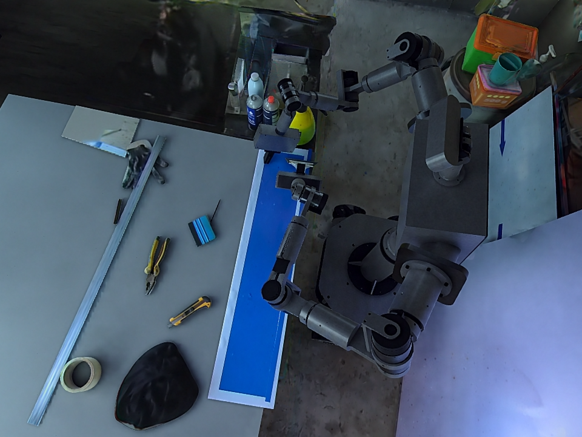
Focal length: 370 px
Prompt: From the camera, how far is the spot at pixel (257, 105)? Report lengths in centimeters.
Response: 151

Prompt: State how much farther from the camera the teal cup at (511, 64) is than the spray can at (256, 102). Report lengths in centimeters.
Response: 26

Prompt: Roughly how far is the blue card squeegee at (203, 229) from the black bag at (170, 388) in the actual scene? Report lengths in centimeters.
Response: 50

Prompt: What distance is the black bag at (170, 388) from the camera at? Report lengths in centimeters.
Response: 111

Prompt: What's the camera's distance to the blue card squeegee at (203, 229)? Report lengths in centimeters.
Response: 130

